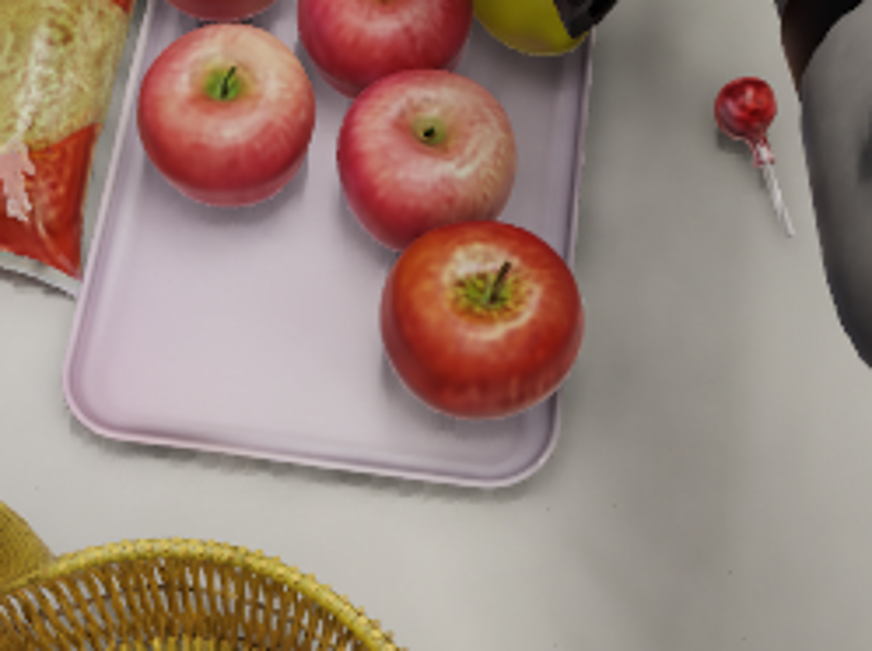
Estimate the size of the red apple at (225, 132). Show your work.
Actual span ≈ 8.1 cm
Edges: (225, 24), (225, 205)
Apparent span = 205 - 24 = 181 px
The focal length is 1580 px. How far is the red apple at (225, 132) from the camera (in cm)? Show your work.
Depth = focal length · actual span / apparent span = 1580 · 8.1 / 181 = 70.7 cm
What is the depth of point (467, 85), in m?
0.689
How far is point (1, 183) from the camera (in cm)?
71.3
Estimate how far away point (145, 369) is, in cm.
70.6
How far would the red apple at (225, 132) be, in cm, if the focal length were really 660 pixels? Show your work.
Depth = focal length · actual span / apparent span = 660 · 8.1 / 181 = 29.5 cm
